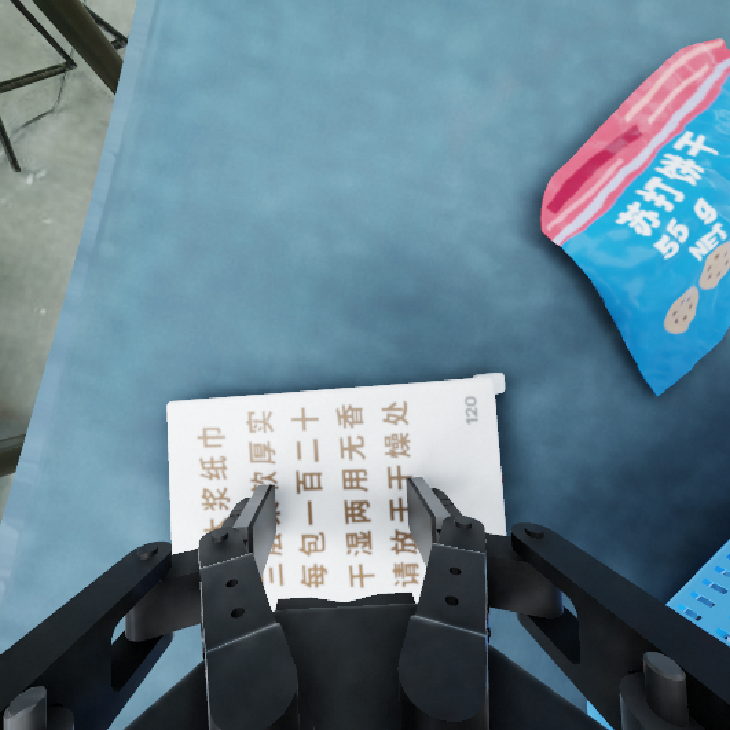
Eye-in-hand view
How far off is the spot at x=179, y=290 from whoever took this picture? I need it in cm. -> 14.6 centimeters
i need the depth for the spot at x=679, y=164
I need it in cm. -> 14.5 centimeters
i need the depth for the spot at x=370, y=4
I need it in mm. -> 149 millimeters
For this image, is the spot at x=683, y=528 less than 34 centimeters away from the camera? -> yes
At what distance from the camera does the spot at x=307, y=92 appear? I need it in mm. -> 148 millimeters
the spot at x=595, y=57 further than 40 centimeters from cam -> no
